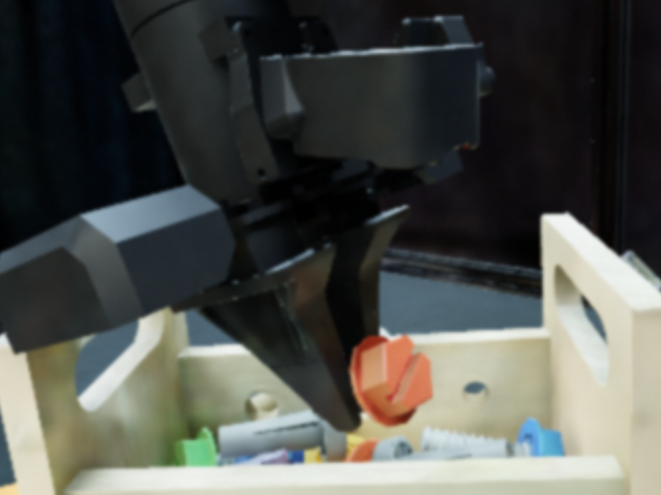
Prompt: How much distance separates the camera from the red headed screw at <398, 390>? Reply in plain English.
Response: Roughly 0.218 m from the viewpoint.

Prompt: How much distance separates the camera from point <19, 141>? Reply in plain English.
Response: Roughly 0.752 m from the viewpoint.

Prompt: How much distance separates the camera from point <341, 117>? Reply in plain English.
Response: Roughly 0.177 m from the viewpoint.

Prompt: How much distance separates the camera from point <547, 23>? Reply in plain English.
Response: Roughly 0.492 m from the viewpoint.

Prompt: How much distance separates the camera from point <247, 324>? Reply in plain English.
Response: Roughly 0.226 m from the viewpoint.

Prompt: How much distance separates the camera from point <280, 245>? Reply in plain English.
Response: Roughly 0.199 m from the viewpoint.

Prompt: Report the depth value at point <241, 363>. Reply in plain English.
Response: 0.312 m, roughly.

Prompt: I want to know how far point <84, 60> is from the camera. Reply in plain English.
Response: It's about 0.792 m away.

